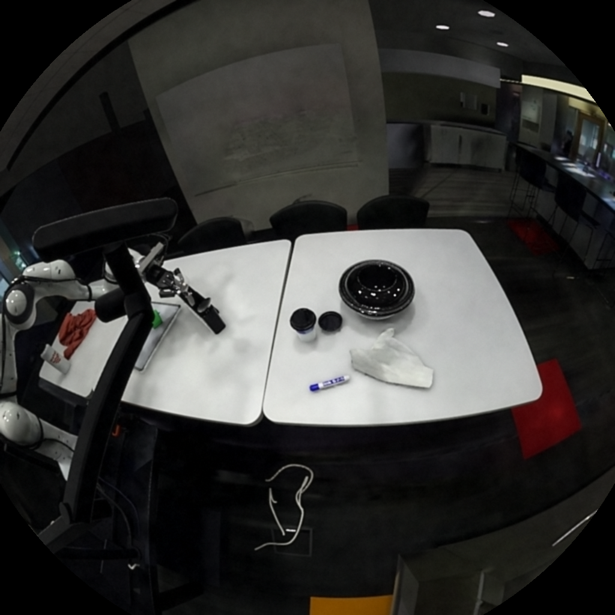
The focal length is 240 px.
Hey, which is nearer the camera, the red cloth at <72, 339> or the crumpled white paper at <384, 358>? crumpled white paper
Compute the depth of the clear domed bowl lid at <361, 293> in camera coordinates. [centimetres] 73.0
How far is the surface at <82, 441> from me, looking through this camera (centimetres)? 12.8
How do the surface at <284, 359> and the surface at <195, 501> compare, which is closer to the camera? surface at <284, 359>
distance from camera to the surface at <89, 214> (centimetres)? 16.4
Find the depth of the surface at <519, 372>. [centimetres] 55.8
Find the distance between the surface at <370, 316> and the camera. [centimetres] 75.7
